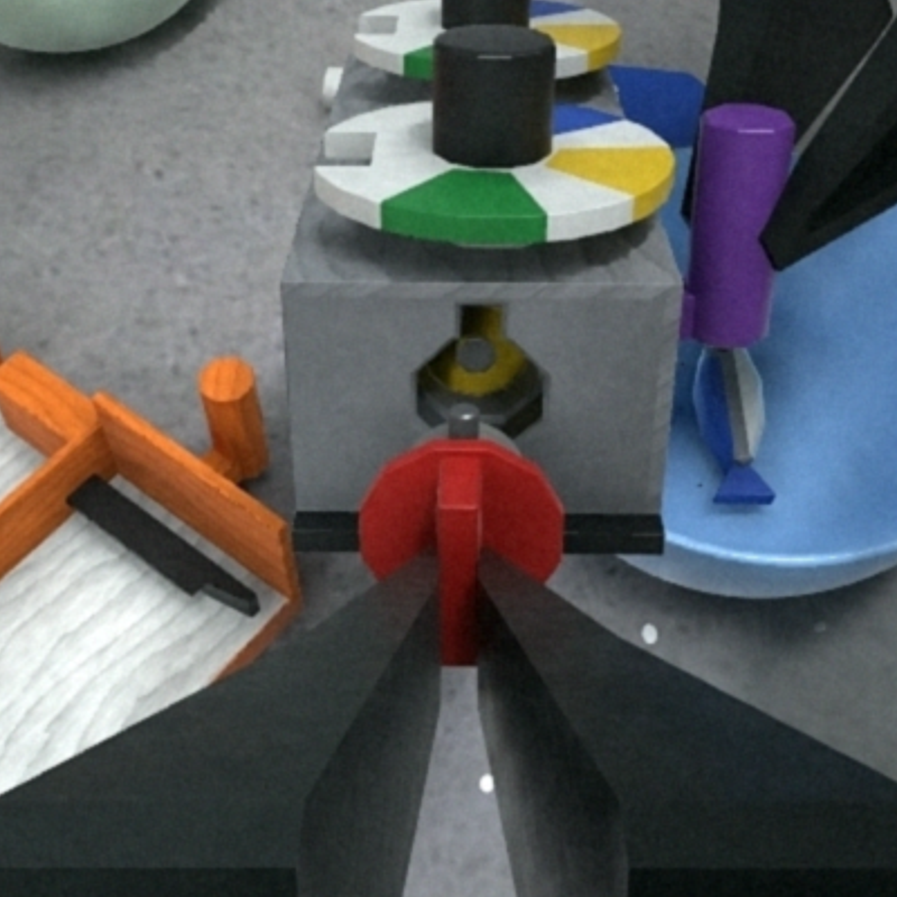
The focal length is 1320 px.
- Find the left/right offset of the sardine relative to the tips of the gripper. In millimeters, please. Tell me briefly.
- Best guess: 74 mm to the right.
- How far forward, along the gripper's axis, is the sardine from the tips of the jaws in millimeters? Tell me briefly.
- About 172 mm along the axis.
